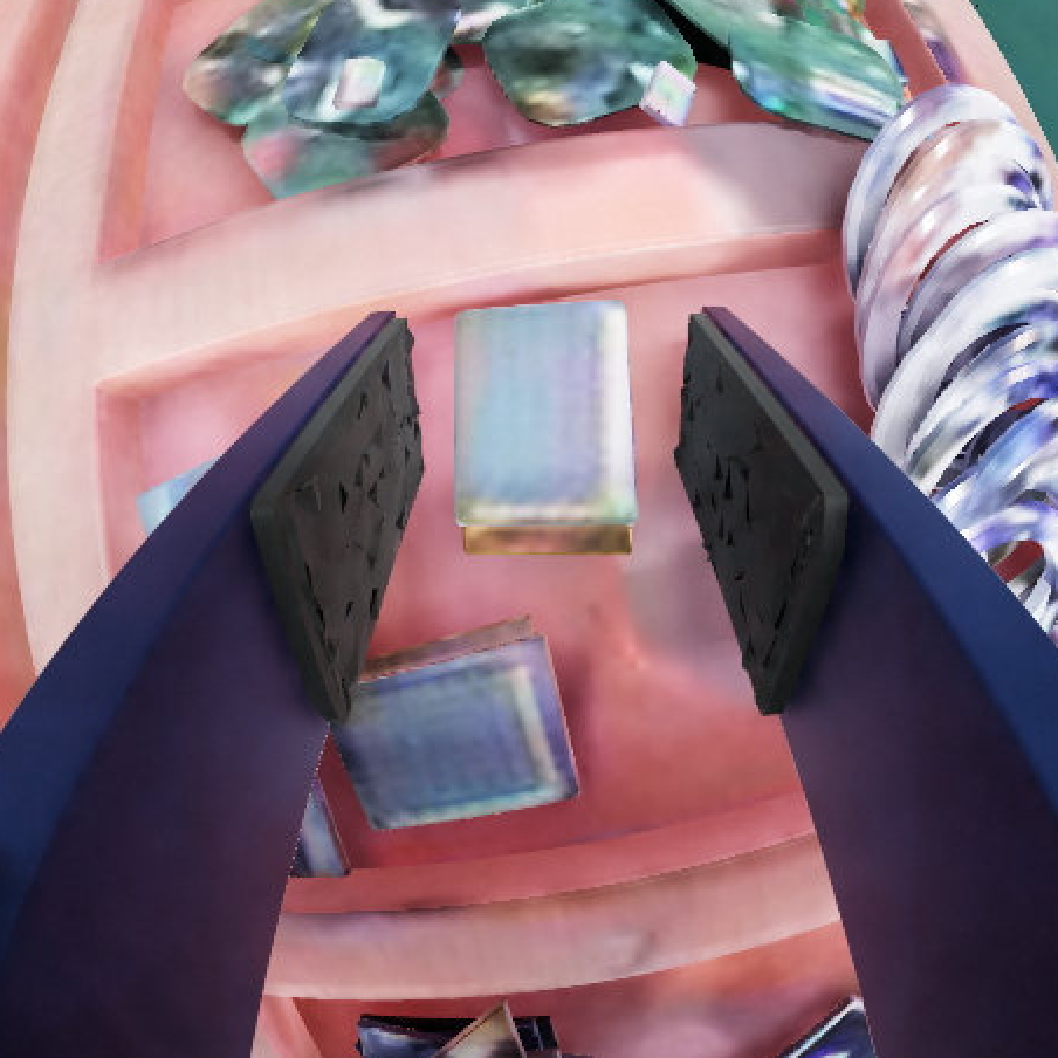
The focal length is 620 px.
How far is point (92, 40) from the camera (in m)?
0.088
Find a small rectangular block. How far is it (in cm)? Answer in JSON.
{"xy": [523, 385], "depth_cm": 9.5}
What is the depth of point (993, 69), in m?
0.092
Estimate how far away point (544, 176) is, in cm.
8.7
